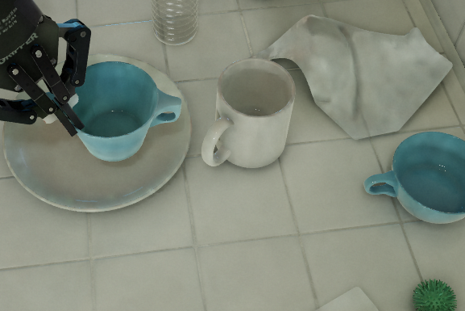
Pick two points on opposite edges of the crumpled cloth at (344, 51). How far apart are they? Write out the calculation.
True size ~ 17.6 cm
Opposite edges: (301, 18), (418, 108)
Size in the image = sqrt((418 - 301)**2 + (108 - 18)**2) = 148 px
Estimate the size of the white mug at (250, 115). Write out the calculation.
True size ~ 12.4 cm
Opposite edges: (238, 165), (264, 59)
Size in the image = sqrt((264 - 238)**2 + (165 - 59)**2) = 109 px
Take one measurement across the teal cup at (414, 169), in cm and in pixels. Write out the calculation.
True size ~ 8.7 cm
Opposite edges: (414, 135), (414, 215)
Size in the image = 215 - 135 = 80 px
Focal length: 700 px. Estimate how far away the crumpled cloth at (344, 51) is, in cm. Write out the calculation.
Distance from the camera = focal length * true size / size in the image = 700 * 17.6 / 148 = 83.2 cm
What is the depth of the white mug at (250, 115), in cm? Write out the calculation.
Distance from the camera = focal length * true size / size in the image = 700 * 12.4 / 109 = 79.6 cm
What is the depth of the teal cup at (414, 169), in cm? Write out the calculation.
Distance from the camera = focal length * true size / size in the image = 700 * 8.7 / 80 = 76.1 cm
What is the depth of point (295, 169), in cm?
79.7
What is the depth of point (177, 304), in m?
0.704
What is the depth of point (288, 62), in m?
0.895
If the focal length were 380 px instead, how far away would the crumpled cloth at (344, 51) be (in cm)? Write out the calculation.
Distance from the camera = focal length * true size / size in the image = 380 * 17.6 / 148 = 45.2 cm
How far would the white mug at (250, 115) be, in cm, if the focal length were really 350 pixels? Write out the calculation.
Distance from the camera = focal length * true size / size in the image = 350 * 12.4 / 109 = 39.8 cm
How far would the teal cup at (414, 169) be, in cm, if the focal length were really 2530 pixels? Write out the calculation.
Distance from the camera = focal length * true size / size in the image = 2530 * 8.7 / 80 = 275.1 cm
